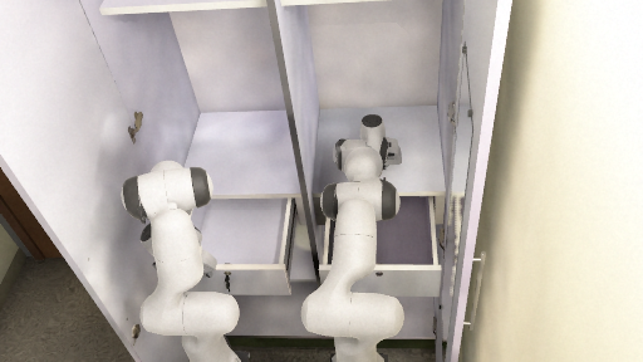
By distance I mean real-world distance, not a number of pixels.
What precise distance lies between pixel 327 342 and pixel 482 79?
83.13 inches

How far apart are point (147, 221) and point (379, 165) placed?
84.3 centimetres

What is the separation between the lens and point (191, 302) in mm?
1532

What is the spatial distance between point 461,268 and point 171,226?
2.402ft

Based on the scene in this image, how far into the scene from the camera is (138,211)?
1444 mm

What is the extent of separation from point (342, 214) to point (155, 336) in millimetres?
963

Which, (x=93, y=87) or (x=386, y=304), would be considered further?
(x=93, y=87)

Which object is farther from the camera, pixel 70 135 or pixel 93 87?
pixel 93 87

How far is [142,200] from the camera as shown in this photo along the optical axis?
4.746ft

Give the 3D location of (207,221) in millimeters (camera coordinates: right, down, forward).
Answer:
(-459, 165, 2452)

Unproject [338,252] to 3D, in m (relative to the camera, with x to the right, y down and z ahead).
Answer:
(0.043, 0.180, 1.536)

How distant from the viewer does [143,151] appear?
6.672 feet

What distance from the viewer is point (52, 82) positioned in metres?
1.502

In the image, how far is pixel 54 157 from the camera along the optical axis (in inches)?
59.42

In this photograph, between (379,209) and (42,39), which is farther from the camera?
(379,209)

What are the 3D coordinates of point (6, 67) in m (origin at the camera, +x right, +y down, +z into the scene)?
(-0.689, -0.249, 1.330)

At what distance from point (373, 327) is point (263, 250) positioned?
36.68 inches

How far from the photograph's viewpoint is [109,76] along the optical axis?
5.910 feet

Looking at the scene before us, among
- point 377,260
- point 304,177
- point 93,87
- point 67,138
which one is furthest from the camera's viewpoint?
point 377,260

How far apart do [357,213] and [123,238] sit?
2.576 feet

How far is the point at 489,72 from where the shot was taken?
1079 mm

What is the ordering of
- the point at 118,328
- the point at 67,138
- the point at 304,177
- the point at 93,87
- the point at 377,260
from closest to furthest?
1. the point at 67,138
2. the point at 93,87
3. the point at 118,328
4. the point at 304,177
5. the point at 377,260

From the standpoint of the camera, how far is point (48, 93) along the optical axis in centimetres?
148.5
